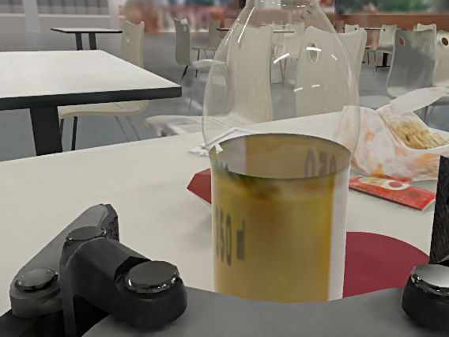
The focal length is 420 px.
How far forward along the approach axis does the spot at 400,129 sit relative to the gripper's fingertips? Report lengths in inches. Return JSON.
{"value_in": 13.1}

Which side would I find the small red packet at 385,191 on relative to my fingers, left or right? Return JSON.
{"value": "right"}

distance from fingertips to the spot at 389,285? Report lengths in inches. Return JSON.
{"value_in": 5.8}

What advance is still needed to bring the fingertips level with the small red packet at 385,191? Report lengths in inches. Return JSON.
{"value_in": 8.9}

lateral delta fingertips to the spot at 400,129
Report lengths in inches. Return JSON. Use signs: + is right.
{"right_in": 6.4}

